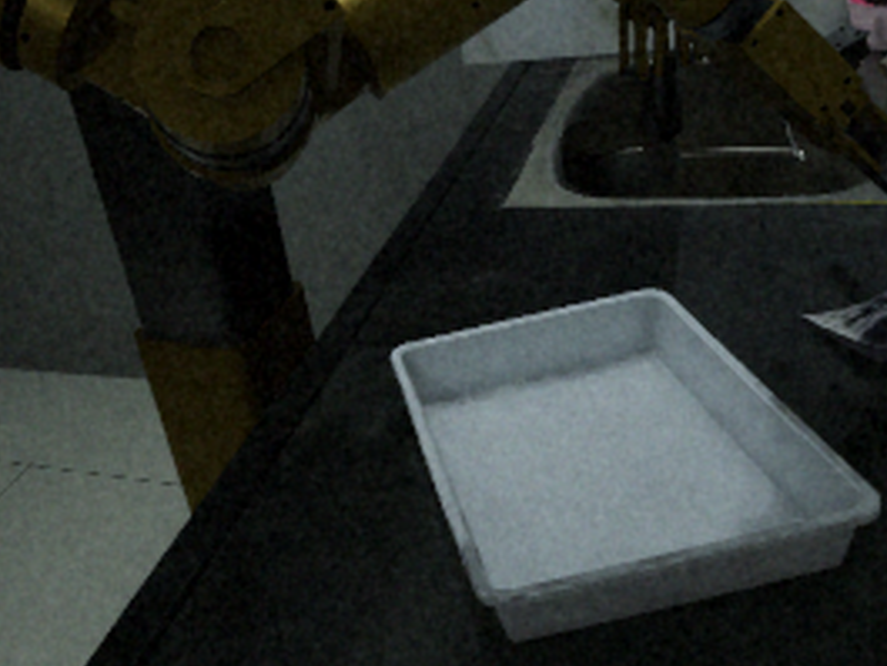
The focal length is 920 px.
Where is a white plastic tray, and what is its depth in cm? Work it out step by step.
Location: (594, 517)
Opposite edges: (439, 498), (794, 415)
Size in pixels = √((794 − 439)² + (498 − 415)²) = 365 px
Actual size ≈ 24.3 cm
Depth = focal length × actual size / size in pixels = 920 × 24.3 / 365 = 61.2 cm
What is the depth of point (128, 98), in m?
0.45
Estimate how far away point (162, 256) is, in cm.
99.8
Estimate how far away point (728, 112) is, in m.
1.52
